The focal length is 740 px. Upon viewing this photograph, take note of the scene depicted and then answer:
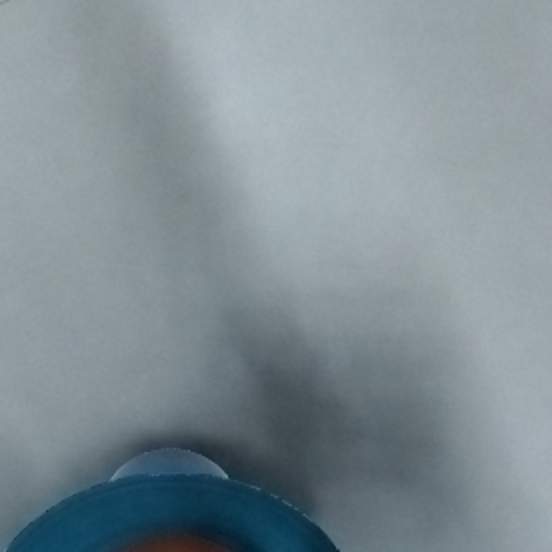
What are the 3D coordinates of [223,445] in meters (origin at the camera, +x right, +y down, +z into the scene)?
(-0.017, 0.051, 0.234)

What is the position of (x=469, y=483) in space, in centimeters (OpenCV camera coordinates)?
(5.8, 6.4, 25.1)

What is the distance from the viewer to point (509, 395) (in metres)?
0.24

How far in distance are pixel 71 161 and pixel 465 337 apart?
0.13m

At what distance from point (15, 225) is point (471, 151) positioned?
129 mm

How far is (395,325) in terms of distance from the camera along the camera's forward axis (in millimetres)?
229

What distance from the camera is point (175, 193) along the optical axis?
0.672ft

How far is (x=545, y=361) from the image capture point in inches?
9.45

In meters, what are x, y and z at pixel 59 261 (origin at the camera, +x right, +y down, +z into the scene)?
(-0.062, -0.004, 0.206)

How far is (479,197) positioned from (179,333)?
0.09m

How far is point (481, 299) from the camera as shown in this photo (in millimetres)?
230

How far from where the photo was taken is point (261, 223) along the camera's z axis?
0.21 meters

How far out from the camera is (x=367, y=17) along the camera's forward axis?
197mm

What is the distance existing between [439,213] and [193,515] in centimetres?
10.6

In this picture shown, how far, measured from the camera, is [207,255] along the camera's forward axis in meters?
0.21

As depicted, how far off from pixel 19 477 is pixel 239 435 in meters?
0.07

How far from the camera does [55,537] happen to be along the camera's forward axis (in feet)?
0.60
